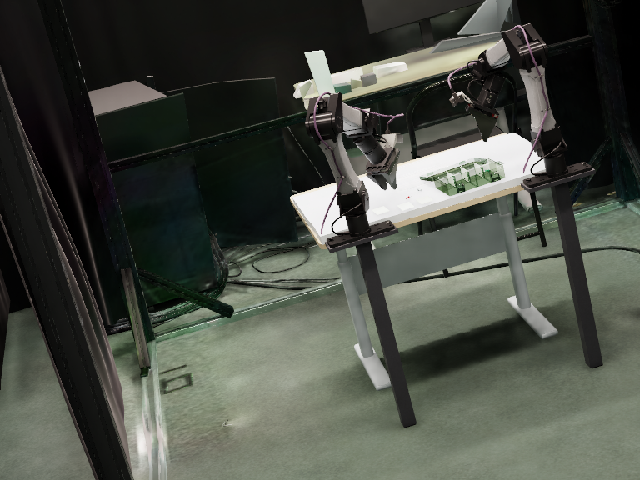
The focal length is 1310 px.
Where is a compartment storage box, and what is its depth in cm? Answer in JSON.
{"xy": [444, 183], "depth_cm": 402.5}
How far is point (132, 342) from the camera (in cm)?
531.2
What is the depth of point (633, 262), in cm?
481.8
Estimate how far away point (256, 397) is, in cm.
452.6
